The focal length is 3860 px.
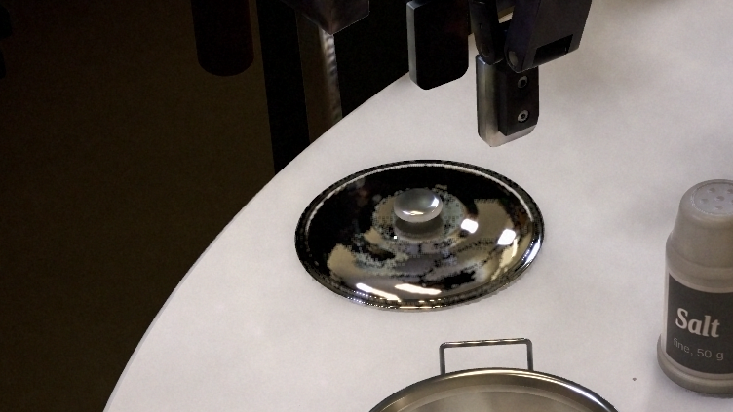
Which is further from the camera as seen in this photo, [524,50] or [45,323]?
[45,323]

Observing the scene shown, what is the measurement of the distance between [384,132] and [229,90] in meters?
1.341

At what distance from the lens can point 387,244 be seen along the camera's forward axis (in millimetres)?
1448

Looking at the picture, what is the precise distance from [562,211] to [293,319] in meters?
0.118

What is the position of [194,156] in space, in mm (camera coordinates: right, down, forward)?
(-124, -36, 2791)

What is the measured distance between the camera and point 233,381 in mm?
1401

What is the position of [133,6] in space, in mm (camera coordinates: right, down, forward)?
(-178, -153, 2957)

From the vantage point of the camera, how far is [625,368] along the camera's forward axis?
4.574ft

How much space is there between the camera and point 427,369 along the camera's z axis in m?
1.400

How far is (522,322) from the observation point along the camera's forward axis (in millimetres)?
1419

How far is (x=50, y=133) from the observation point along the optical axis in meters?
2.824

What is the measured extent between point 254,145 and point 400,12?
110.8cm

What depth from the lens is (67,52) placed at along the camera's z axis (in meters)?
2.910

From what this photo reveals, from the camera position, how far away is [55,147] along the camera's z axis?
2810 millimetres

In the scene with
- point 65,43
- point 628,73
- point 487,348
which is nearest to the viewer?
point 487,348

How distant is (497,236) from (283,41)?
26.2 cm

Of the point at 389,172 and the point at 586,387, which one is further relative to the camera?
the point at 389,172
